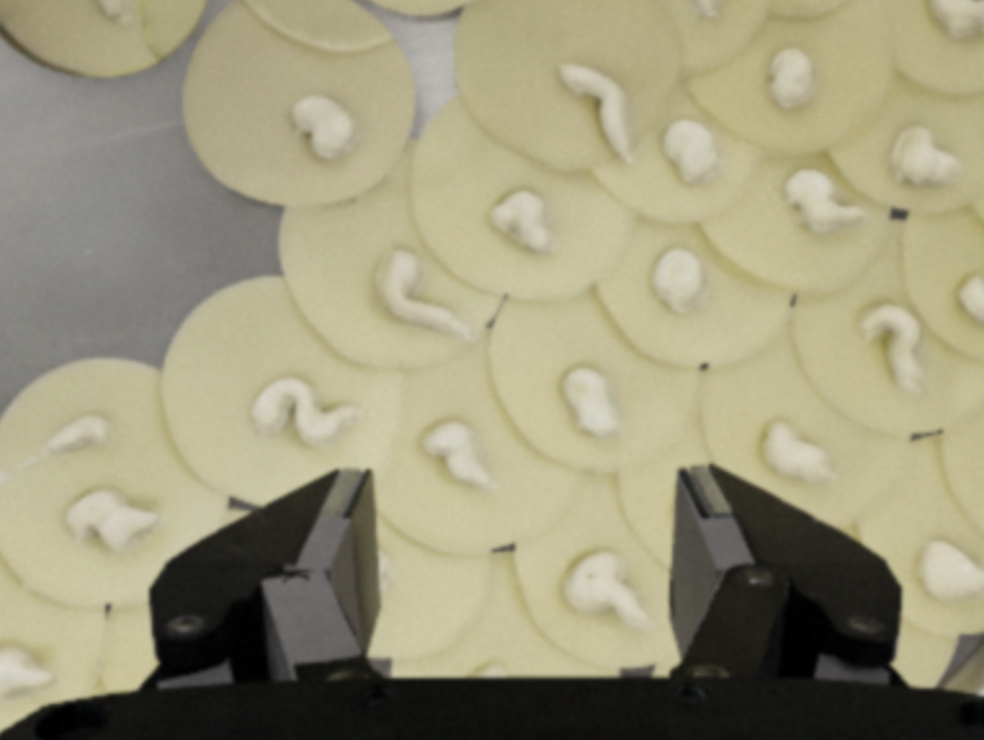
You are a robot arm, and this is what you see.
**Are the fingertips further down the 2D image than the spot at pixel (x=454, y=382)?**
Yes.

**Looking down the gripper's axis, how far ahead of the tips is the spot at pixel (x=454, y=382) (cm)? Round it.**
The spot at pixel (x=454, y=382): 21 centimeters.

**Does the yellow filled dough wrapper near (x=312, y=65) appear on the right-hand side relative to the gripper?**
no

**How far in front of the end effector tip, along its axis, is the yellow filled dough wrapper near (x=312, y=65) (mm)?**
Estimated 248 millimeters.

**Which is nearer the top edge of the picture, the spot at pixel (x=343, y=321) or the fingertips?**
The spot at pixel (x=343, y=321) is nearer the top of the picture than the fingertips.

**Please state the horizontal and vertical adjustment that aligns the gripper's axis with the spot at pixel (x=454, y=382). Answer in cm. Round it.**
The gripper should go 3 centimeters left and 3 centimeters down.

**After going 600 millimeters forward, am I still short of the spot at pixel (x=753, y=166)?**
no

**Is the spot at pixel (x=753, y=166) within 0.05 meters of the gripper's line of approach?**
no

